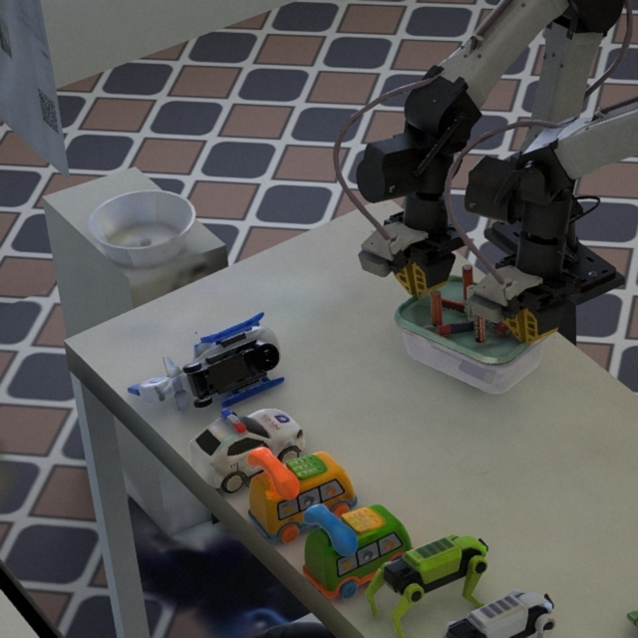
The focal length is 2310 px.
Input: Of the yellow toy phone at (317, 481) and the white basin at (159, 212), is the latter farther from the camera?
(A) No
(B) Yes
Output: B
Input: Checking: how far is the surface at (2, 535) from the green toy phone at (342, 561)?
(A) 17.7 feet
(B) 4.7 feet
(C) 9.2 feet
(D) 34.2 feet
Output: B
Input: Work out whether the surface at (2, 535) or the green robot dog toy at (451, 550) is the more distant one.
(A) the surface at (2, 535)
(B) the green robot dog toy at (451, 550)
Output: A
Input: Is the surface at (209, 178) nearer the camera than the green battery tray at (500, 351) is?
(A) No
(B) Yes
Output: A
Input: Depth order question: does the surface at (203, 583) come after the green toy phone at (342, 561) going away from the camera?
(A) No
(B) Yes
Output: B
